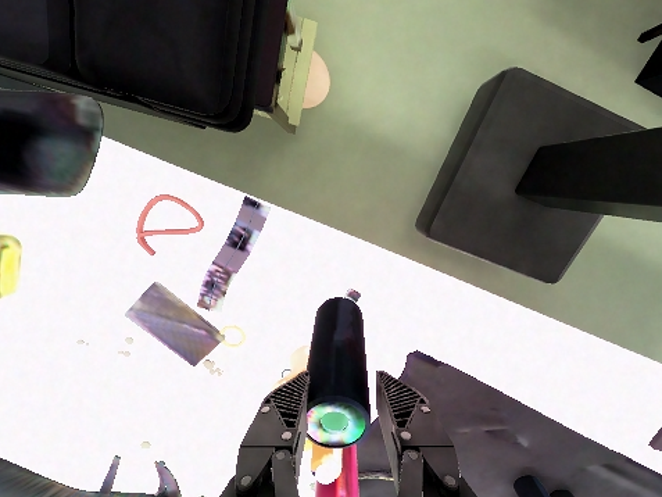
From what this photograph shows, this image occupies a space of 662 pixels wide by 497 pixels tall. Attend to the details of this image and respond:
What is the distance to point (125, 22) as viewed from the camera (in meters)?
0.42

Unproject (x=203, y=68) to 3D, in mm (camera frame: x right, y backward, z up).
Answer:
(-238, -444, 339)

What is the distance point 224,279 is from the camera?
1.232 ft

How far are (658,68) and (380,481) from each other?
1.65 meters

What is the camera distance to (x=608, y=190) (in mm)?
494

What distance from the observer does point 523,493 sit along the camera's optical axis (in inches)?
18.01

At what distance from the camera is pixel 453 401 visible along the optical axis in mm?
431

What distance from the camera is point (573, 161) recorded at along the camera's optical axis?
0.59 m

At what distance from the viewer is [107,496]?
522 millimetres

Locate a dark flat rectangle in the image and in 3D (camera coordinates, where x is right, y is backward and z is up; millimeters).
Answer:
(147,310), at (-290, -389, -98)

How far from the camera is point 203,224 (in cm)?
34.8

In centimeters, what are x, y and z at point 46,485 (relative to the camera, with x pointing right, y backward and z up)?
(-57.4, -51.3, -48.0)

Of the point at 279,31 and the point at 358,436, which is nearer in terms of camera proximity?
the point at 358,436

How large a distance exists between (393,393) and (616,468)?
0.73 m

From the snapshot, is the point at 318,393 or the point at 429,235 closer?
the point at 318,393

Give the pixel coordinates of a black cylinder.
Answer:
(340, 393)

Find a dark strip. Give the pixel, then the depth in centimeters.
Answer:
(218, 286), 37.9 centimeters

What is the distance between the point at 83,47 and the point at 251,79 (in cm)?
29.5

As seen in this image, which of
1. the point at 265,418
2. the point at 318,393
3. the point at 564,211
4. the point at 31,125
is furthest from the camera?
the point at 564,211

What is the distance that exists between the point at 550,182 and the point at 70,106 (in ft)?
3.34
